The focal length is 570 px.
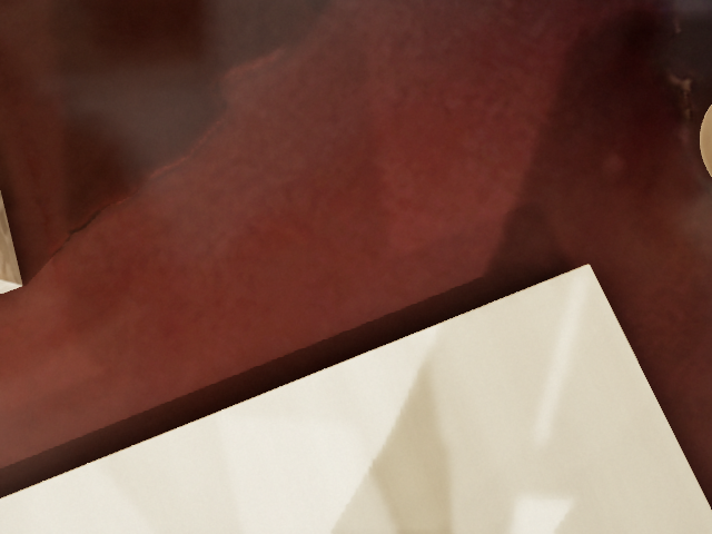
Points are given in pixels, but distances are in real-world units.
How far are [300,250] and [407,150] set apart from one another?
0.047 meters

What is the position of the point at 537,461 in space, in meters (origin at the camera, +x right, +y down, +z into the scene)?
(0.046, 0.050, 0.147)

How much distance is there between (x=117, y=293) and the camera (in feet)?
0.598

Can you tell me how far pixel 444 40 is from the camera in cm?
19.2

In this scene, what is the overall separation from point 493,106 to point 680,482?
0.119 meters

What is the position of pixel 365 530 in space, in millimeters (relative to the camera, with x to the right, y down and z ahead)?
(2, 67, 146)

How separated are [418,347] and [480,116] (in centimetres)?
8.0

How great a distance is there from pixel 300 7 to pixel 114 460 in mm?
155

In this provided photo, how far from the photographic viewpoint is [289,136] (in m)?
0.189

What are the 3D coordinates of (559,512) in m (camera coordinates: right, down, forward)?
(0.051, 0.061, 0.144)

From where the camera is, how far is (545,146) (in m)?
0.182

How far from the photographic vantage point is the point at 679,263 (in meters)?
0.171

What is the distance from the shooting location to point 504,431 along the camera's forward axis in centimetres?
14.9

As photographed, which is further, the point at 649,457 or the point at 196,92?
the point at 196,92

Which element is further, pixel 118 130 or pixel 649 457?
pixel 118 130

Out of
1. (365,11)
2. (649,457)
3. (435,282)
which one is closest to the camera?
(649,457)

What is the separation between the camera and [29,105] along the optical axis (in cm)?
19.9

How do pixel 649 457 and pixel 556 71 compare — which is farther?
pixel 556 71

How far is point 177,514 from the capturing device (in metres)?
0.151

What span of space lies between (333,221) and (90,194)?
0.267ft

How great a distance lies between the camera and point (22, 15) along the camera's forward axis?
0.677 ft

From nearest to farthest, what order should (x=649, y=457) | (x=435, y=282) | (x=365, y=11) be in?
(x=649, y=457) → (x=435, y=282) → (x=365, y=11)

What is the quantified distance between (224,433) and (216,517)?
0.021 m
